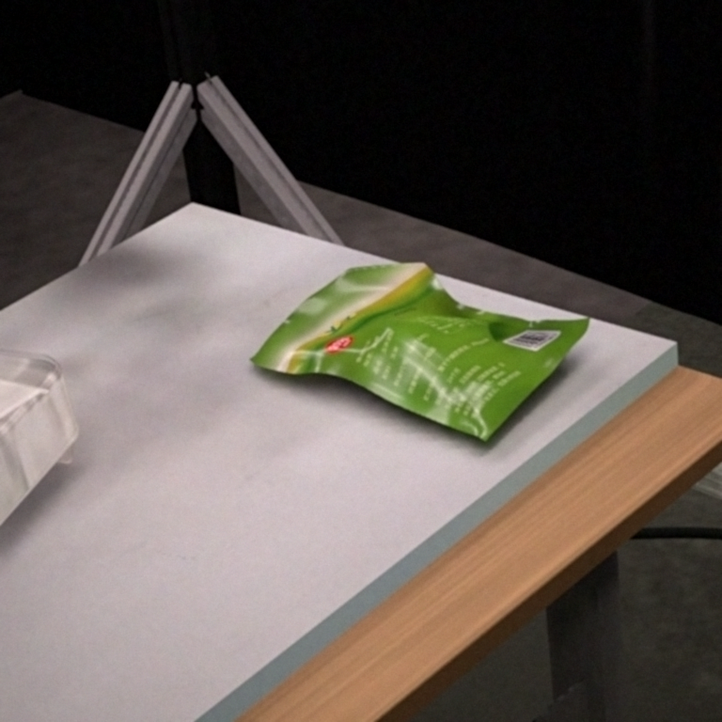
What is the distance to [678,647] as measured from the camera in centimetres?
231.1

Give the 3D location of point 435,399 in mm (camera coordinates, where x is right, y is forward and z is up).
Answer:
(51, 1494, -26)

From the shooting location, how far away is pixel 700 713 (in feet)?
7.265

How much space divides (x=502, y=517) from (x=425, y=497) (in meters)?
0.053

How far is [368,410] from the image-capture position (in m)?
1.539

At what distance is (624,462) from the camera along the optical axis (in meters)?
1.479

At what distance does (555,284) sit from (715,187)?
308 millimetres

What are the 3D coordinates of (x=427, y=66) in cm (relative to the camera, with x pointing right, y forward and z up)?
(9.5, 313.7, 42.3)

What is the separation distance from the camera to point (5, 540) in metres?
1.445

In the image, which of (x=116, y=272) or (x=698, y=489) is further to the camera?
(x=698, y=489)

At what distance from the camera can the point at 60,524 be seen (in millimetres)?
1454

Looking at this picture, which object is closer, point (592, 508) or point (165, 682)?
point (165, 682)

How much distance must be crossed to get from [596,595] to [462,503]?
26.8cm

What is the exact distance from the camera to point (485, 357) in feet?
4.981

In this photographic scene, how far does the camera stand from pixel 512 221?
3.122 m

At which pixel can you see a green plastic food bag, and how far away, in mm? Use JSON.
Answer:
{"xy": [461, 372], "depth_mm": 1504}

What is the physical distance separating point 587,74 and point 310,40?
1.774 feet

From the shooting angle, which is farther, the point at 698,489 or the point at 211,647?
the point at 698,489
